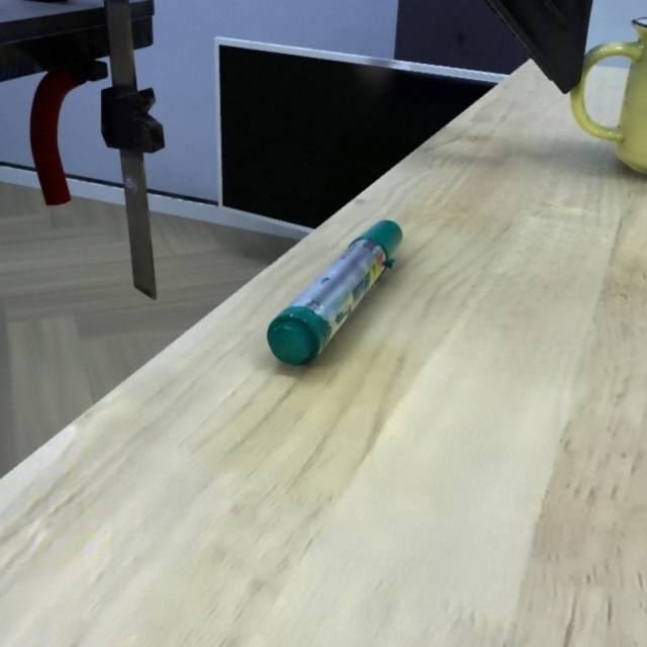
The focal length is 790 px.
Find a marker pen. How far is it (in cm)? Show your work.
Position in the image: (305, 320)
Edges: (310, 284), (345, 318)
Apparent size = √((345 − 310)² + (318 − 284)²) = 49 px
Physical size ≈ 1.8 cm
Distance from the camera = focal length × physical size ÷ apparent size = 790 × 1.8 ÷ 49 = 29.0 cm
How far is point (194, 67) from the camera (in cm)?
216.0
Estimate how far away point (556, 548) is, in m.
0.20
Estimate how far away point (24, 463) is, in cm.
22.3
